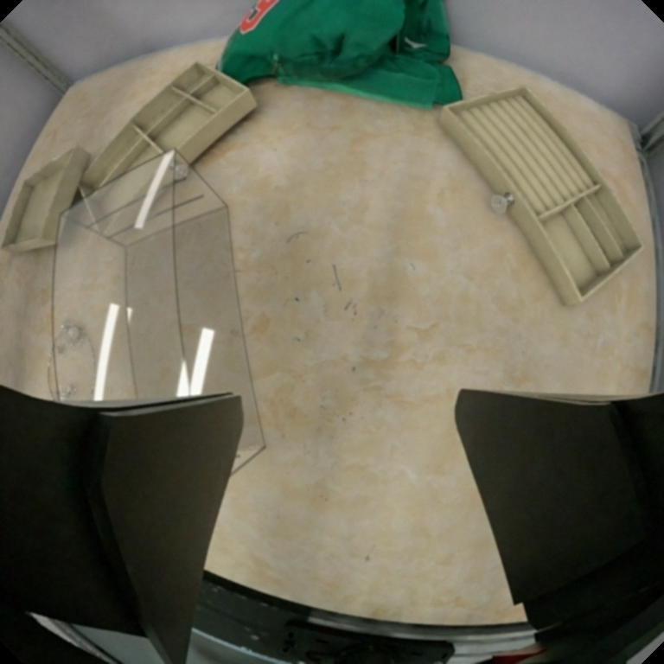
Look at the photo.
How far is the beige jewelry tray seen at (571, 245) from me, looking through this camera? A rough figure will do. Approximately 24 cm.
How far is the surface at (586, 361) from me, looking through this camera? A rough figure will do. Approximately 23 cm.
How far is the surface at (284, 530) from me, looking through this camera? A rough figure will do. Approximately 25 cm.
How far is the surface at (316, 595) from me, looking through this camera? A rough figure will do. Approximately 24 cm.
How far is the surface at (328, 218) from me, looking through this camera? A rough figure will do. Approximately 27 cm.
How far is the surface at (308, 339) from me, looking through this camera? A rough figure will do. Approximately 26 cm.
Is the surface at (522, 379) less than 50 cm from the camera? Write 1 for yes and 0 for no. 1
